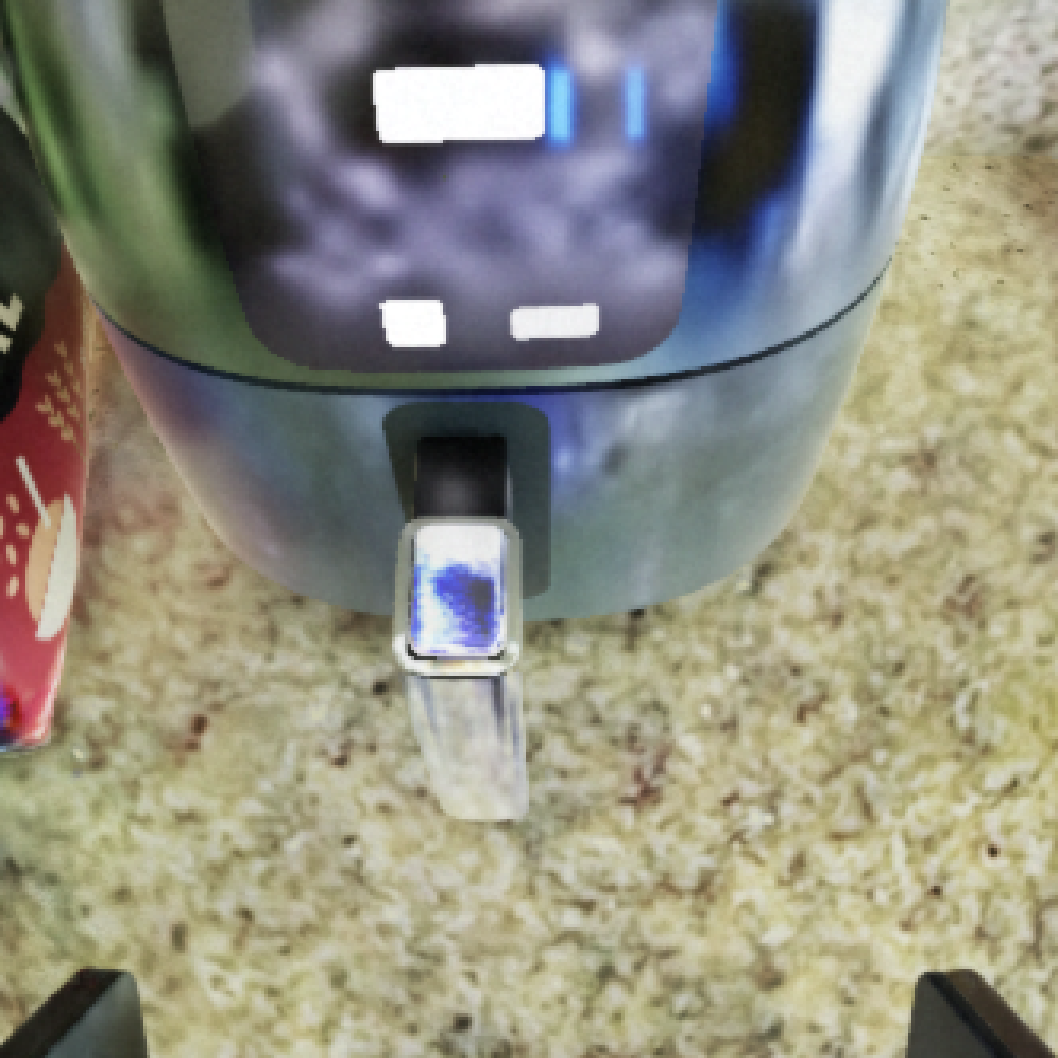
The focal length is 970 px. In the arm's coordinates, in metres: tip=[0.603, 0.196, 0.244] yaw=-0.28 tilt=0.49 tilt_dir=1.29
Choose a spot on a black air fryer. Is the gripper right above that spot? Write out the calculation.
Black air fryer: at (549, 55)
Where the gripper would land: (542, 1005)
Offset right in the image ≈ 0.003 m
Offset up in the image ≈ 0.156 m
Image right, in the arm's axes = (cos(yaw), sin(yaw)) = (cos(-0.28), sin(-0.28)) = (0.961, -0.276)
Image up, in the arm's axes = (-sin(yaw), cos(yaw)) = (0.276, 0.961)
Move = offset right · image right + offset up · image up = 0.003 · (0.961, -0.276) + 0.156 · (0.276, 0.961) = (0.046, 0.149) m
Target = tip + move = (0.603, 0.196) + (0.046, 0.149) = (0.649, 0.345) m
Length of the move = √(0.046² + 0.149²) = 0.156 m
Lined up (within 0.02 m)? 0.156 ≥ 0.02, so no
